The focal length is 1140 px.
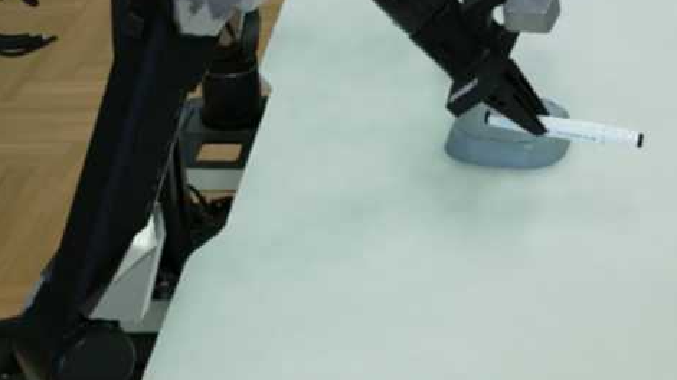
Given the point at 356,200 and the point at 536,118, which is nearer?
the point at 536,118

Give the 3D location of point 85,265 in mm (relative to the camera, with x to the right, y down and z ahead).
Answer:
(-194, 58, 887)

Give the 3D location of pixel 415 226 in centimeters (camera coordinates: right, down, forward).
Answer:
(7.4, 3.5, 109.7)

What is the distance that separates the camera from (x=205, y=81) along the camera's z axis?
59.43 inches

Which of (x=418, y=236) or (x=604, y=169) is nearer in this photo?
(x=418, y=236)

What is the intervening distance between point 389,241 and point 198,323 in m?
0.200

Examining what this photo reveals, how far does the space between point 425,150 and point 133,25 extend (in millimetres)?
448

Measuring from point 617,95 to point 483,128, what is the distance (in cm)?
19.1

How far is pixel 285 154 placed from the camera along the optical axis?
1241mm

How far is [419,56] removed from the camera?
142.4 centimetres

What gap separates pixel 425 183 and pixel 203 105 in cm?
47.2

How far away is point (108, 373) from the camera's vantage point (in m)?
0.915

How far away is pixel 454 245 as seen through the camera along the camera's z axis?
1063 millimetres

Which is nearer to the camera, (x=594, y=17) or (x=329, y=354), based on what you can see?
(x=329, y=354)

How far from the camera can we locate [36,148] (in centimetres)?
280.3

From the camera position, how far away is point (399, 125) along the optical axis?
127.4 centimetres

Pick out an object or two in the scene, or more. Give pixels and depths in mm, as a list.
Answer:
- white marker [579, 131]: 1058 mm

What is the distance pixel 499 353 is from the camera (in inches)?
36.45
